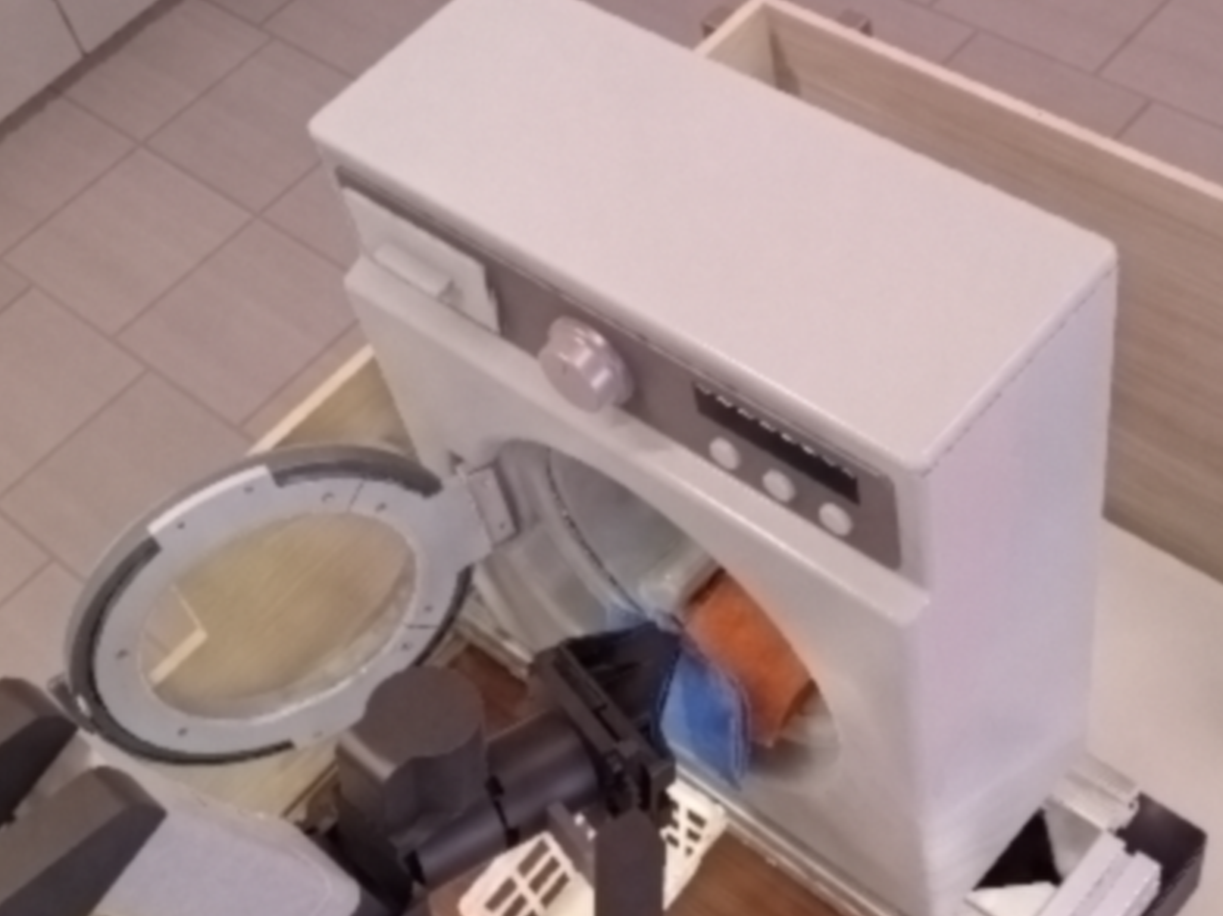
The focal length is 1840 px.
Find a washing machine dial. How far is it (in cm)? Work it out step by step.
Position in the image: (598, 376)
Endpoints: (547, 331), (619, 403)
Apparent size = √((619 − 547)² + (403 − 331)²) = 102 px
Actual size ≈ 4.8 cm
Distance = focal length × actual size ÷ apparent size = 1840 × 4.8 ÷ 102 = 86.6 cm
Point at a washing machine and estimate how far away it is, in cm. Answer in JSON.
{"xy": [893, 495], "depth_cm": 75.4}
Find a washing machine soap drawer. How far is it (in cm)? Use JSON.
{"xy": [467, 276], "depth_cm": 88.6}
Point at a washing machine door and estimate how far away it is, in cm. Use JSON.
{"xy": [264, 629], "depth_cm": 106.8}
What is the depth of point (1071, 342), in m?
0.778
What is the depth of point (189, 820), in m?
0.750
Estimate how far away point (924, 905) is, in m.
1.044
